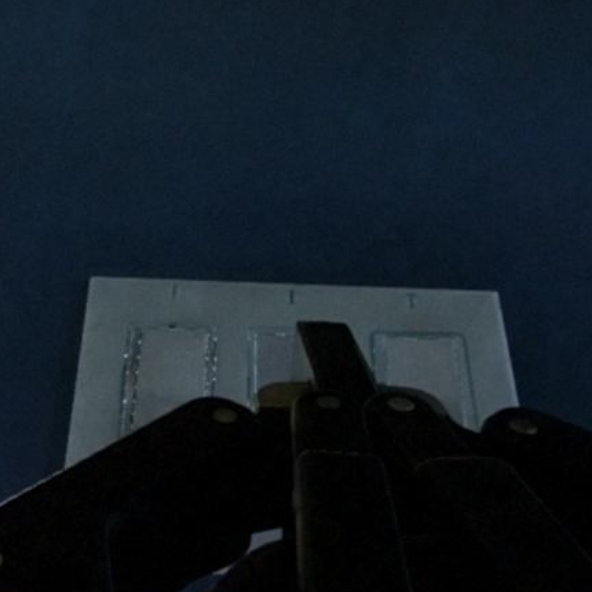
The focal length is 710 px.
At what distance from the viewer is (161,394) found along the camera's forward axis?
25.2 centimetres

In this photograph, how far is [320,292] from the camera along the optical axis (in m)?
0.287

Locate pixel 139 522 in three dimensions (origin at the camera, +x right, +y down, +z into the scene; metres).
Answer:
(-0.023, 0.033, 0.097)

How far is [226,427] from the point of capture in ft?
0.371

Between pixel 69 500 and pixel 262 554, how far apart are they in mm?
27

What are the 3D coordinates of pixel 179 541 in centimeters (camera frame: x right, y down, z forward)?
(-2.0, 4.3, 11.9)

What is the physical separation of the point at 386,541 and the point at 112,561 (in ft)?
0.148

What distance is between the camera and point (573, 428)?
0.125m

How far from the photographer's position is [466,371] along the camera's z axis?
0.275 meters

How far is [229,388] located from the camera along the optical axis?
259mm

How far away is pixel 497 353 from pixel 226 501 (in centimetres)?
18.8

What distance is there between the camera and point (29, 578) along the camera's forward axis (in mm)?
77

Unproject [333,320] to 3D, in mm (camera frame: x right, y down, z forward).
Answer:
(12, 11, 281)

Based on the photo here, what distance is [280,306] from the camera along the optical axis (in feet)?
0.924

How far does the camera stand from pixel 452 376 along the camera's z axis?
272 millimetres
